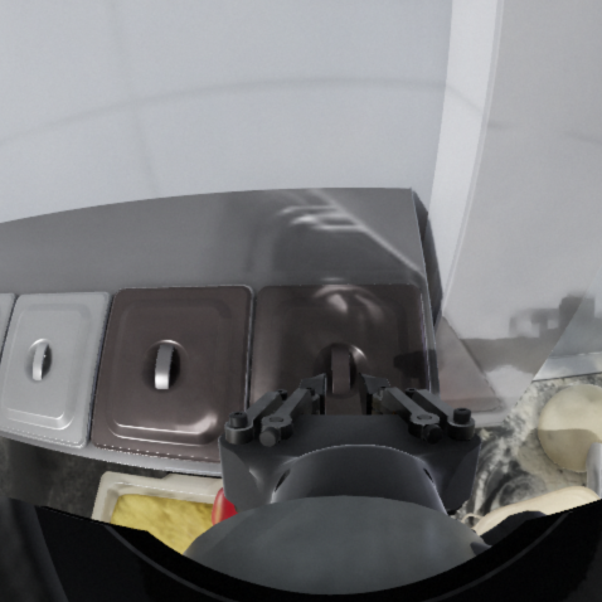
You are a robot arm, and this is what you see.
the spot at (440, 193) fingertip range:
0.261 m
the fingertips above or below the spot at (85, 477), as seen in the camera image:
above
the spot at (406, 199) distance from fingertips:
0.255 m
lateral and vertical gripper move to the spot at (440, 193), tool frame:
right: 0.116 m and up: 0.155 m
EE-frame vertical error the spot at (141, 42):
up: 0.312 m
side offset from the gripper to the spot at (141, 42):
left: 0.202 m
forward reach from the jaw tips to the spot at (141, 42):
0.079 m
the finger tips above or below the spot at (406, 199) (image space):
below
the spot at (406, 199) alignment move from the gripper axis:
right: 0.079 m and up: 0.149 m
